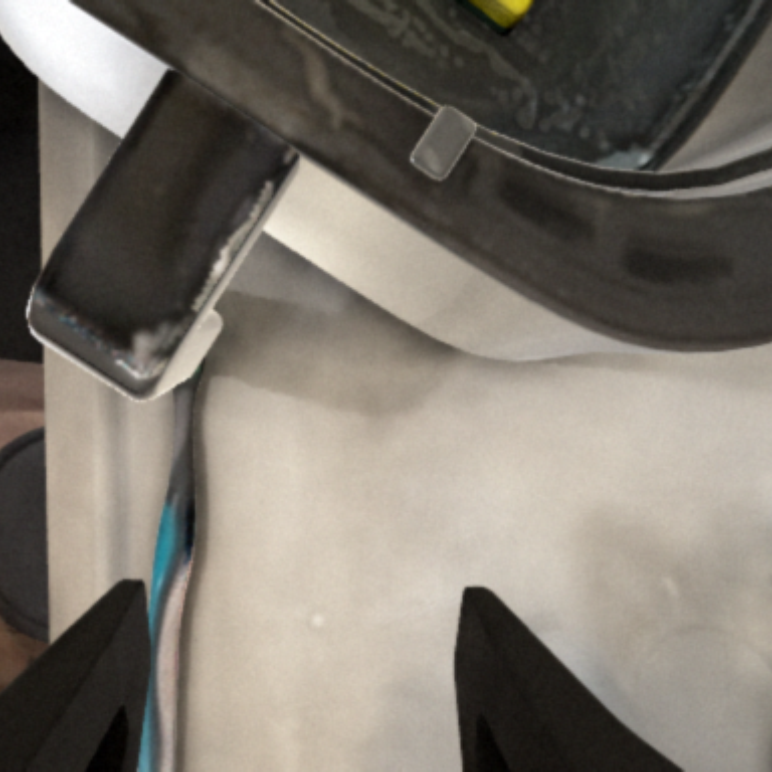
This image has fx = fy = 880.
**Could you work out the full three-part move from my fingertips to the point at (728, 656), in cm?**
right 15.3 centimetres; down 16.2 centimetres; forward 15.0 centimetres

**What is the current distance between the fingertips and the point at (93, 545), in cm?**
21.4 centimetres

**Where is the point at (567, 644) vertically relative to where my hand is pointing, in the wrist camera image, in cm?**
down 15.8 centimetres

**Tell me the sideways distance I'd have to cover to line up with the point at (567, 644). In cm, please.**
right 9.4 centimetres

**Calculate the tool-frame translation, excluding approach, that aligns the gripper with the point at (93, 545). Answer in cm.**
left 7.7 centimetres; down 12.1 centimetres

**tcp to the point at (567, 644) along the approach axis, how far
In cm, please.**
15.1 centimetres

